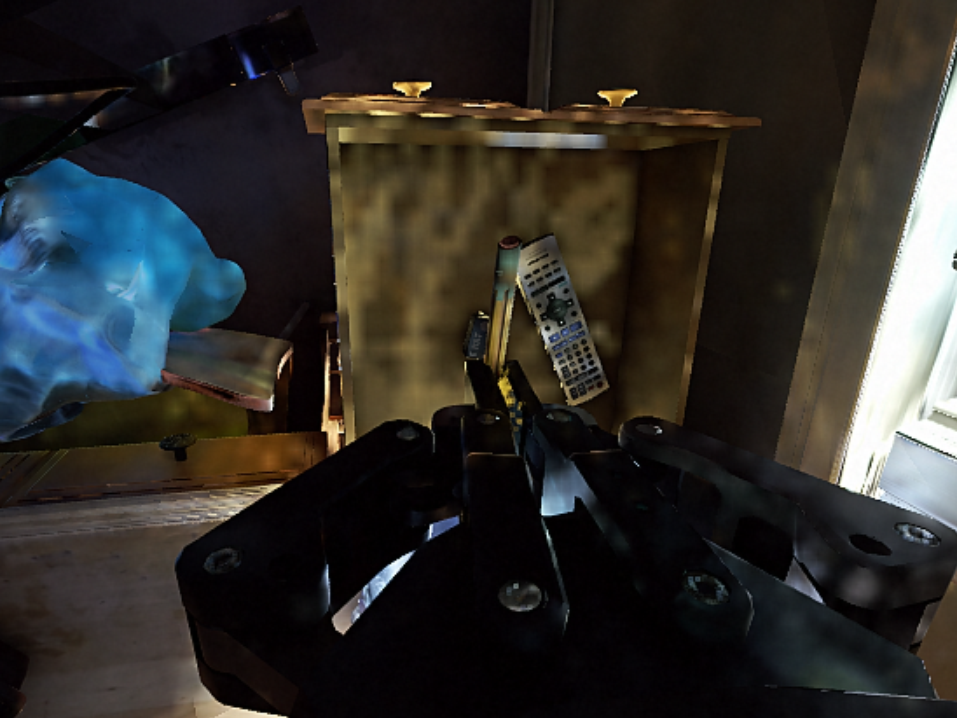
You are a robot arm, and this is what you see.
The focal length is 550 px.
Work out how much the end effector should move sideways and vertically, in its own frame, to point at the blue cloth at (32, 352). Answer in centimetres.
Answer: 23.2 centimetres to the left and 3.7 centimetres down
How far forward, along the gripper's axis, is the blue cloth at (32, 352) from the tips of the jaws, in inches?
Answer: 5.5 inches
